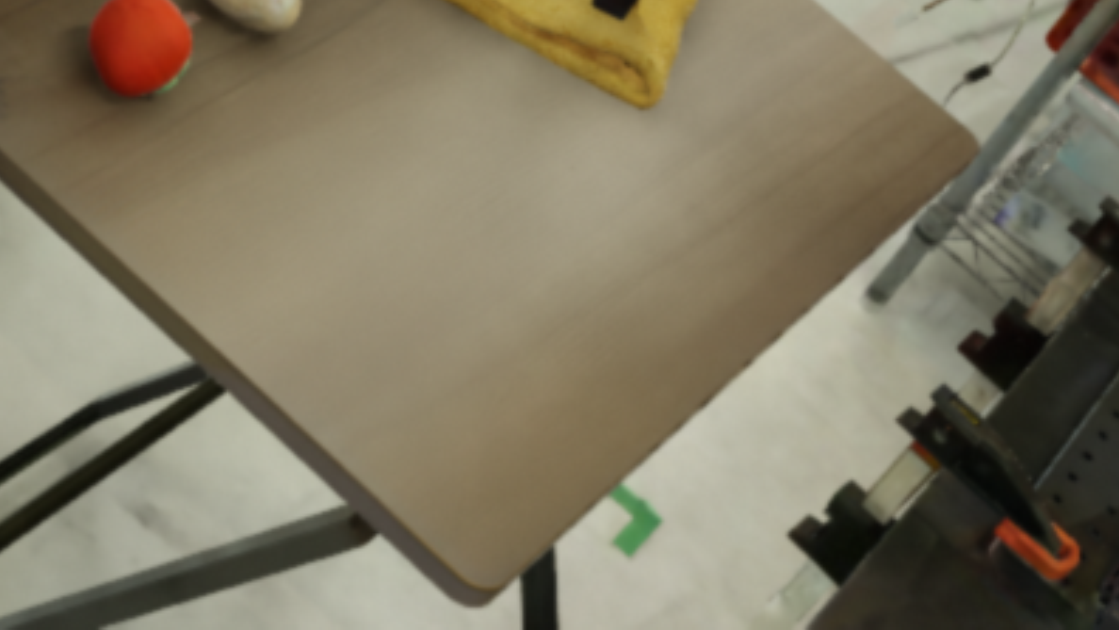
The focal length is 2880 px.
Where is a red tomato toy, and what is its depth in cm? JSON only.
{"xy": [128, 40], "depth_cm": 142.4}
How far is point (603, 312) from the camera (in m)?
1.51
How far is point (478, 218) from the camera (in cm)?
151.4
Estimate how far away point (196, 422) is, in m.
2.35
